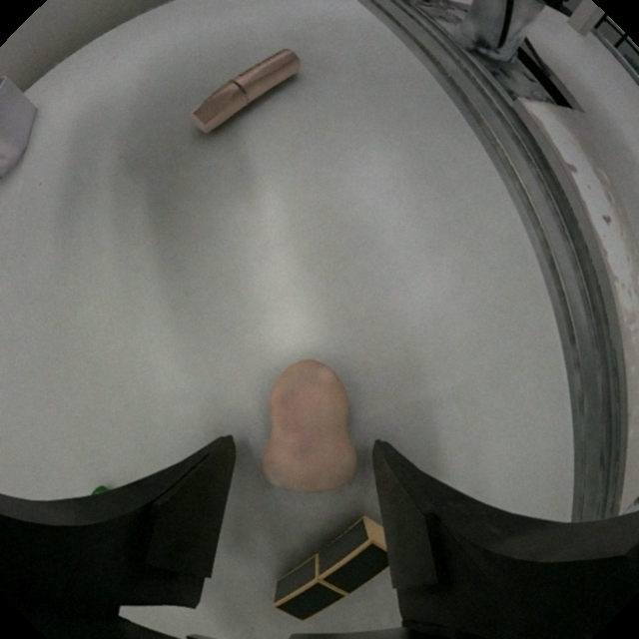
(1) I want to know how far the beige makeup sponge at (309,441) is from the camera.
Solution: I'd say 100 millimeters.
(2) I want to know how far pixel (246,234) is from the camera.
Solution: I'd say 141 millimeters.
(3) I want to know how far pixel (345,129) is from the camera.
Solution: I'd say 148 millimeters.
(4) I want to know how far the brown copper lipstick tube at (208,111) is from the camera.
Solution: I'd say 130 millimeters.
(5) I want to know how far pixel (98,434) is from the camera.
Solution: I'd say 129 millimeters.
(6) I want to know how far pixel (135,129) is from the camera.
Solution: I'd say 148 millimeters.
